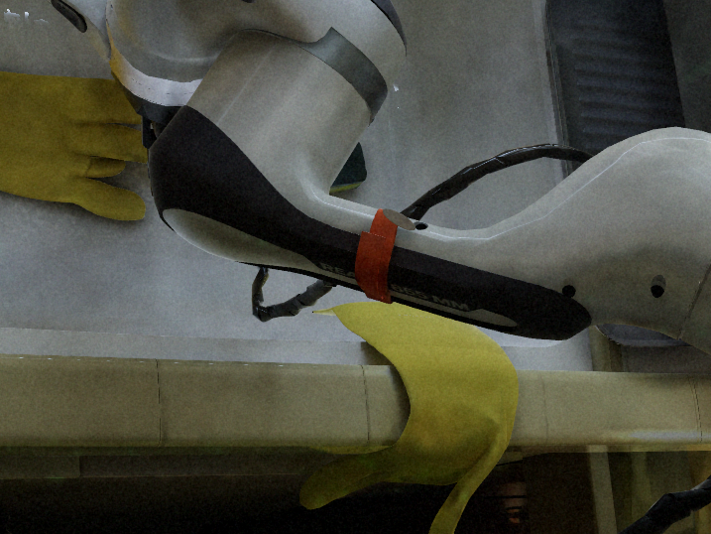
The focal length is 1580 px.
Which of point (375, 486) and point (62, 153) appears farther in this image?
point (375, 486)

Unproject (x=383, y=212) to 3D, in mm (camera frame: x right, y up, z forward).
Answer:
(15, 29, 848)

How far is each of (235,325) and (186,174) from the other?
39.1 centimetres

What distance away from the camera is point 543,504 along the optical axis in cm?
135.1

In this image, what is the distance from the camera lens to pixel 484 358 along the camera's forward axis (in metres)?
1.124

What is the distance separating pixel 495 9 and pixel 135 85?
423 mm

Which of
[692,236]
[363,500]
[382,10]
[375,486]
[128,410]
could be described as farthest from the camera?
[363,500]

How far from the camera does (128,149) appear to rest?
3.898 ft

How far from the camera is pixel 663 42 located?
130.5cm

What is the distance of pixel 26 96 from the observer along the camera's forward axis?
45.94 inches

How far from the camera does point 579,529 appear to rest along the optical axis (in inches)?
51.68

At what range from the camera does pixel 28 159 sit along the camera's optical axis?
3.784 feet

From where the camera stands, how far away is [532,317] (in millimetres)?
837

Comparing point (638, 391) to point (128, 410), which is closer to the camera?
point (128, 410)

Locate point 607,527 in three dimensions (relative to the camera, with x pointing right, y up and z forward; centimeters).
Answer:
(20.7, -21.4, 130.0)

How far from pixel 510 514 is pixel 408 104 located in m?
0.549

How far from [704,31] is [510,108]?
16.9 centimetres

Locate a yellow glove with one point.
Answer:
(478, 414)
